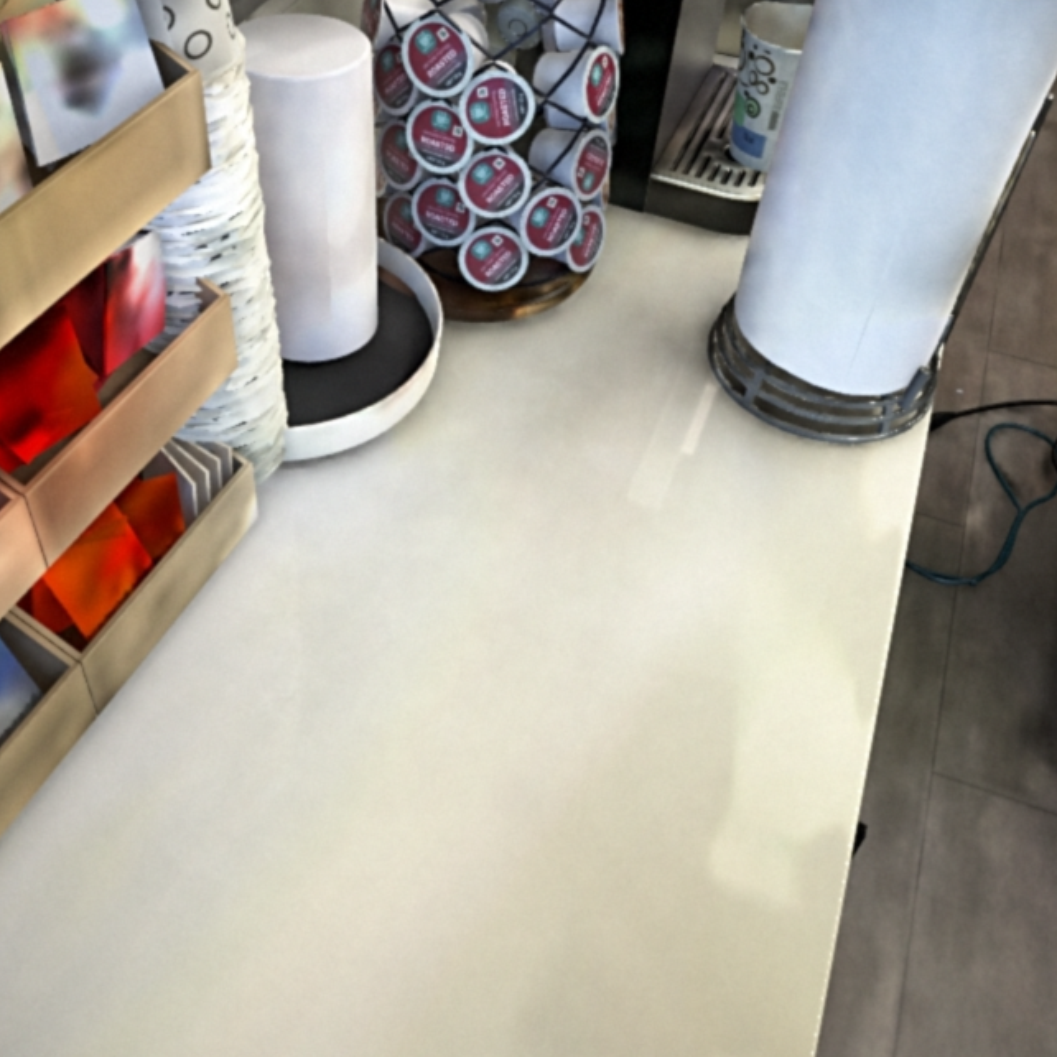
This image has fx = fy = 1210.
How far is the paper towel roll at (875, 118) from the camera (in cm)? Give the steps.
Physical size: about 13.8 cm
Edges: (793, 83), (1009, 176)
Size in pixels = sqrt((1009 - 793)^2 + (176 - 83)^2) = 235 px
Distance = focal length * physical size / size in pixels = 1210 * 13.8 / 235 = 71.1 cm
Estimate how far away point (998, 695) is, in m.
1.719
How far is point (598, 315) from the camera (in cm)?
92.8
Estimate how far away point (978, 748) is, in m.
1.658
